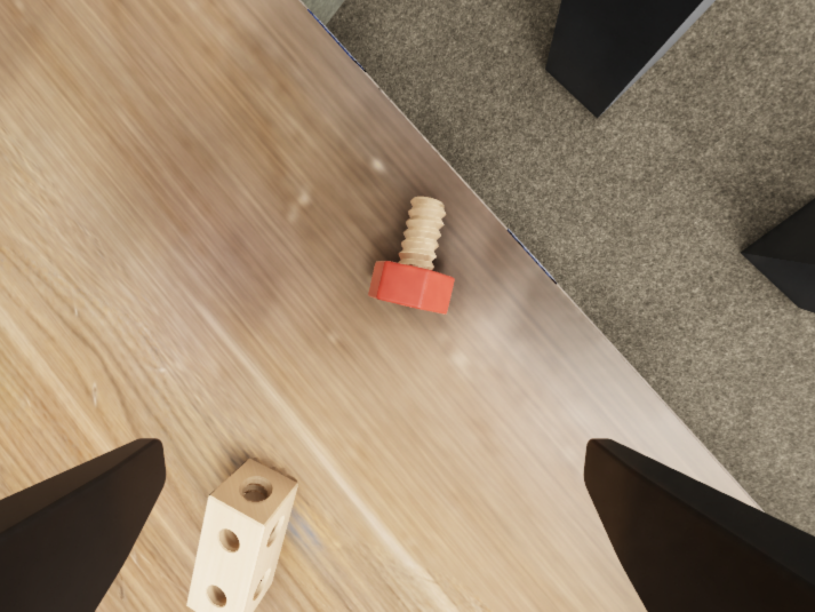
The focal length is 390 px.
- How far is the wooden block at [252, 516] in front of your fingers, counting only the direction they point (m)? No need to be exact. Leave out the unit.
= 0.06
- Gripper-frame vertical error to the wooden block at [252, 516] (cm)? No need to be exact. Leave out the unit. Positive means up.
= -6
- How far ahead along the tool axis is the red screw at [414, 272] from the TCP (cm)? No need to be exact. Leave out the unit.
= 4
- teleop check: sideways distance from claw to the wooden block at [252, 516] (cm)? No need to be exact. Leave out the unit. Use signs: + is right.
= -5
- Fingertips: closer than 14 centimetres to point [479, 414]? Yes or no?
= yes
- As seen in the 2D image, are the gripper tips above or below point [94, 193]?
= below
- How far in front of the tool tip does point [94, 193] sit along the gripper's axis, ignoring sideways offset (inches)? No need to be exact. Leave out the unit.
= 4
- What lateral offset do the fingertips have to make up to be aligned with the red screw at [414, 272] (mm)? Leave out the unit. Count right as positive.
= +11
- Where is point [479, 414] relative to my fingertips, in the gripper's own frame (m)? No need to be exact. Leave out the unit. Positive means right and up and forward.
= +0.04, -0.02, +0.06
